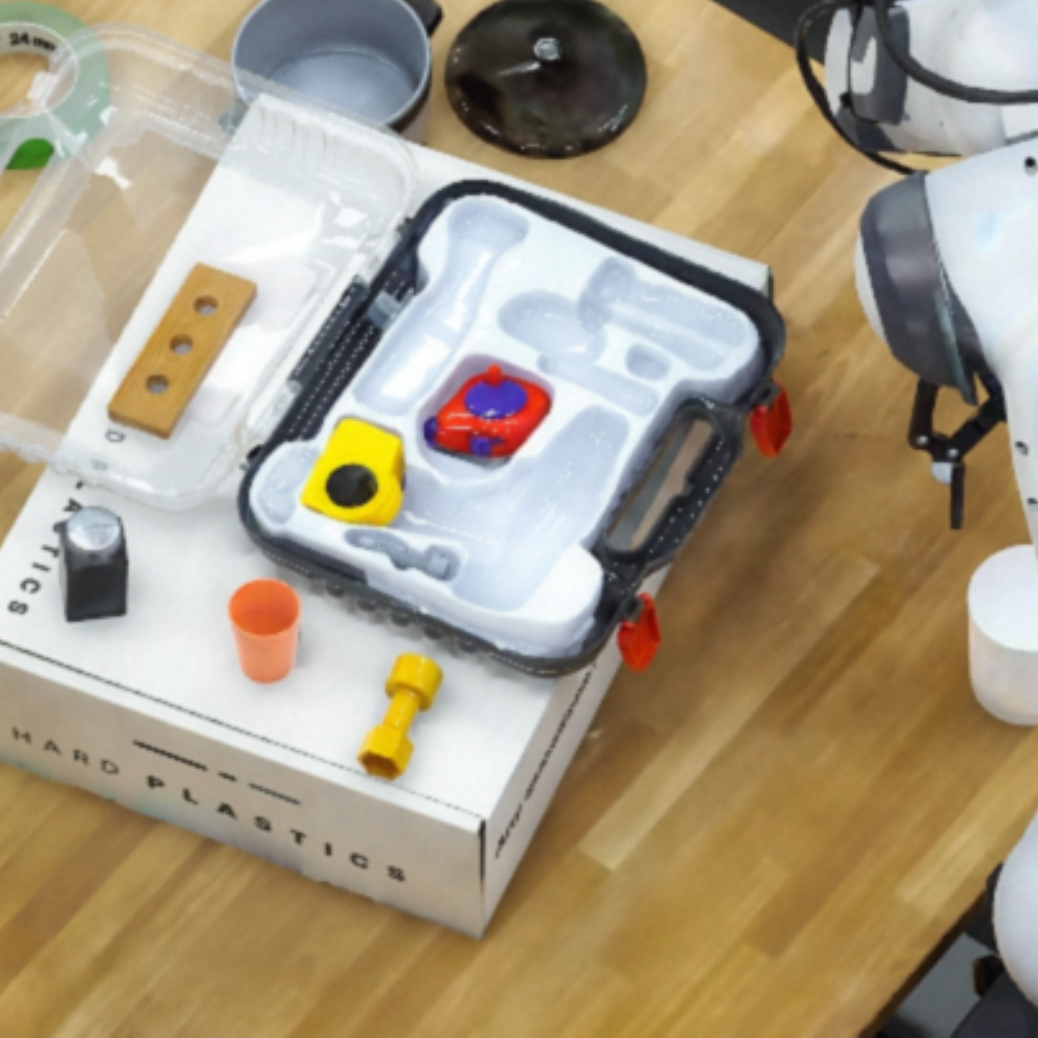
The yellow toy seen at (368, 471) is approximately 0.05 m in width.
The green tape roll seen at (24, 21) lies at roughly 4.84 m from the camera.
